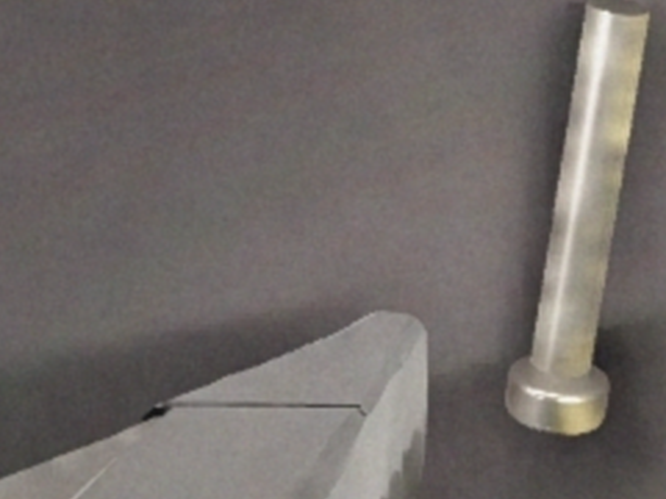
1. Looking at this photo, what's the depth of point (165, 156)? Answer in cm. Write numbers in words.
fifteen centimetres
2. The screw located at (575, 386) — depth? Answer in cm. Write numbers in words.
fifteen centimetres
3. I'd like the distance from the camera to point (292, 422). Answer in cm. Write numbers in words.
eleven centimetres
4. Can you tell how far point (309, 92) is from the camera? Answer in cm. Write numbers in words.
fifteen centimetres
5. distance camera point (659, 483)
Answer in cm. Write numbers in words.
sixteen centimetres
